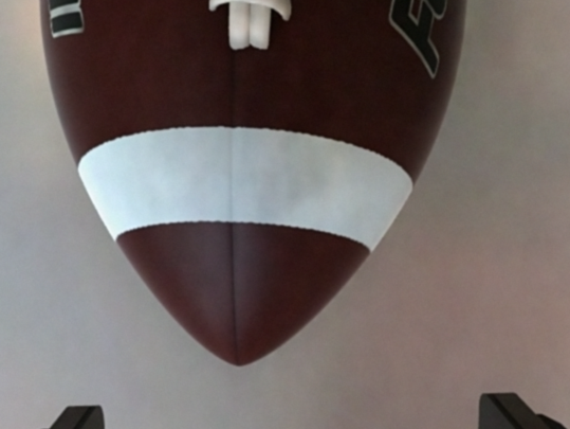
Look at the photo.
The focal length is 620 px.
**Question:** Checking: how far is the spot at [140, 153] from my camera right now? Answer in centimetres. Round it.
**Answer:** 17 centimetres

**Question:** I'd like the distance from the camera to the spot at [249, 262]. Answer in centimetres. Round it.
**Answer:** 18 centimetres

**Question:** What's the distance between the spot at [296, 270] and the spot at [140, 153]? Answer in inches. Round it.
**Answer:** 2 inches

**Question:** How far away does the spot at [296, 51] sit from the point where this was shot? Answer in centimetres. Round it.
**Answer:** 16 centimetres

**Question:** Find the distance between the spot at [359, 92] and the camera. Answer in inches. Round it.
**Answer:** 7 inches

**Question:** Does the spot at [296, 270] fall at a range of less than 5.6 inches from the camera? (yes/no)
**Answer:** no

